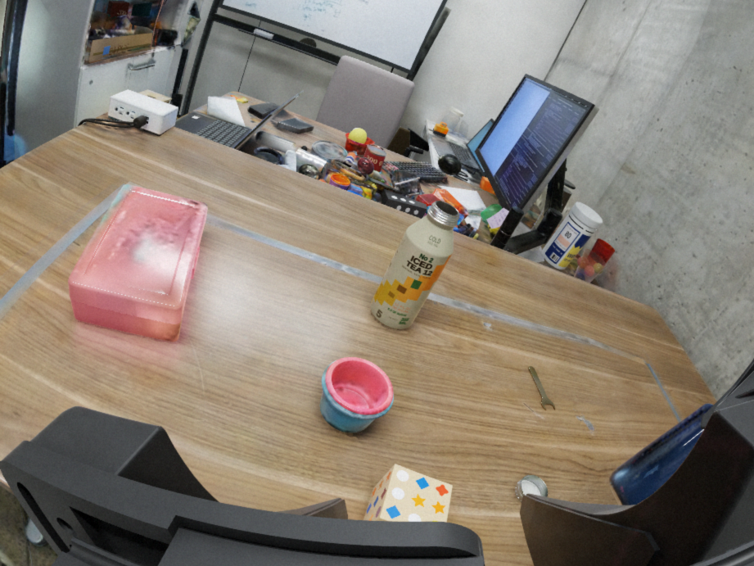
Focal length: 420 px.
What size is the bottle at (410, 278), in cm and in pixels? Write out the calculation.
Actual size: about 18.3 cm
Endpoints: (387, 325), (448, 203)
Apparent size = sqrt((448 - 387)^2 + (325 - 203)^2) = 136 px
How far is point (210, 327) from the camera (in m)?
0.421
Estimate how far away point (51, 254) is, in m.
0.369
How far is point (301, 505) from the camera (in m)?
0.300
